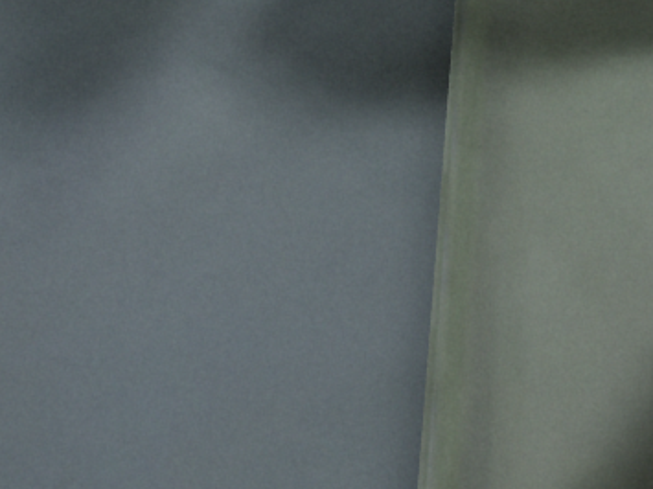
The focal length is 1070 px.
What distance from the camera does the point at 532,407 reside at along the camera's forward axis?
0.700 feet

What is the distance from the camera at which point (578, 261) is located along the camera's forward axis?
8.88 inches

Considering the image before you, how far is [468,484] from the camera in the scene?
0.209 m

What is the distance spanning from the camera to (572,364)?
214 mm

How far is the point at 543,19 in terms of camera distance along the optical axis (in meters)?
0.267
